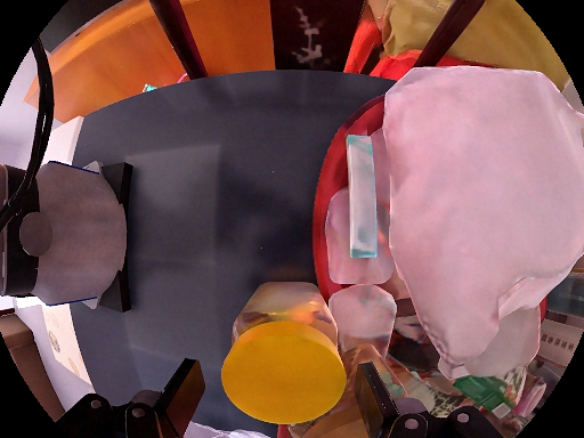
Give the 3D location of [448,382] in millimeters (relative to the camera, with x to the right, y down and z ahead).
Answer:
(176, 184, 145)

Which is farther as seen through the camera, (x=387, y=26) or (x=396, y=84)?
(x=387, y=26)

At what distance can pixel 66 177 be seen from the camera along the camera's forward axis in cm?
12.5

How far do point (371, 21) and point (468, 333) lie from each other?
0.743 m

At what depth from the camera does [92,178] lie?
6.47 inches

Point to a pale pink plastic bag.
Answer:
(455,185)

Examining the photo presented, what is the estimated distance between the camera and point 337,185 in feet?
0.612

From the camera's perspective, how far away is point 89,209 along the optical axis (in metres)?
0.142

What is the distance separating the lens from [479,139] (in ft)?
0.293

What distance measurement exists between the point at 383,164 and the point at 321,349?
180 millimetres

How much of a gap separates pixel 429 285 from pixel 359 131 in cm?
14.5

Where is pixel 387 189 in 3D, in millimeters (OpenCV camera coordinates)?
(93, -29, 196)

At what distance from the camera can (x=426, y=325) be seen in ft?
0.342

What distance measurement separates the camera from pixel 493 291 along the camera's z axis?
70 millimetres

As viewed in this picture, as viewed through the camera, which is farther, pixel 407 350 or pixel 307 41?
pixel 307 41

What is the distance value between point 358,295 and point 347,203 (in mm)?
68

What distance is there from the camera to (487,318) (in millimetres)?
72
